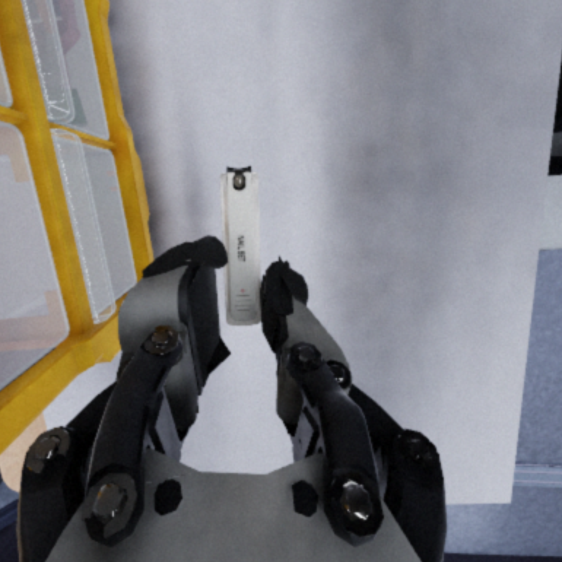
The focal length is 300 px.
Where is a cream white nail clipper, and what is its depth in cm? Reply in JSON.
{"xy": [243, 285], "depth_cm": 12.4}
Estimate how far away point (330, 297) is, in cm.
28.4
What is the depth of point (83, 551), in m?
0.05
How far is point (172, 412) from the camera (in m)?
0.09
